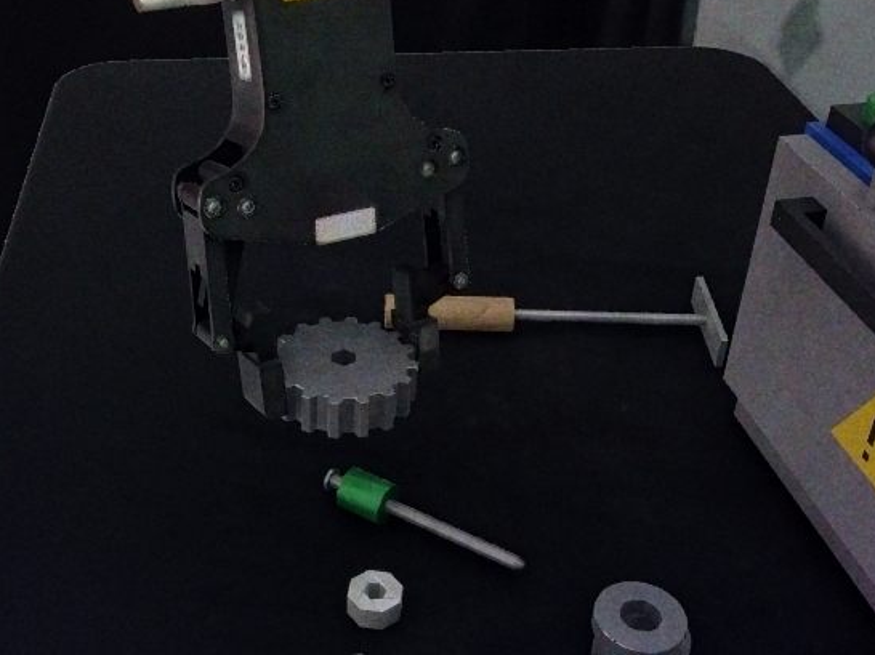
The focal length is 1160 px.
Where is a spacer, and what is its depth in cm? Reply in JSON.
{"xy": [369, 591], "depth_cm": 48.9}
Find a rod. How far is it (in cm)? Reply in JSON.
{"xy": [372, 505], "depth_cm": 52.0}
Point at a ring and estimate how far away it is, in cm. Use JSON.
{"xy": [620, 601], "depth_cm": 46.2}
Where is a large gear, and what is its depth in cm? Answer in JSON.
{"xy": [343, 393], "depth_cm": 35.7}
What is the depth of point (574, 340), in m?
0.65
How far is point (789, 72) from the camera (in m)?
0.96
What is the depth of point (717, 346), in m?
0.63
